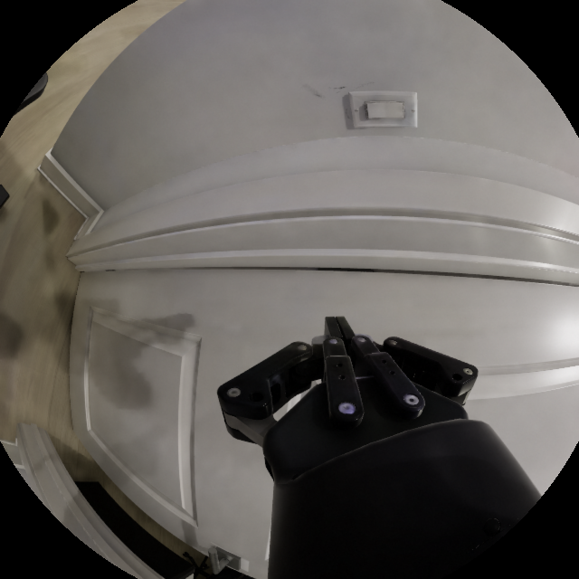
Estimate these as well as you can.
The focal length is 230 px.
> Is the surface at column 296, row 236 nearer to the camera than the surface at column 230, row 291, or the other way round?
surface at column 296, row 236
> Am I right that the surface at column 74, row 200 is closer to the camera than the light switch rocker near column 374, row 108, or not?
no
> How far into the scene is the surface at column 302, row 68, counting from the camera? Answer in inches. Digits only.
9.3
> From the camera's point of view, is the surface at column 124, row 139 or the surface at column 367, row 113 farther away?
surface at column 124, row 139
> How far off is the surface at column 411, row 91 from whoever took this picture? Answer in inches. Digits only.
8.9
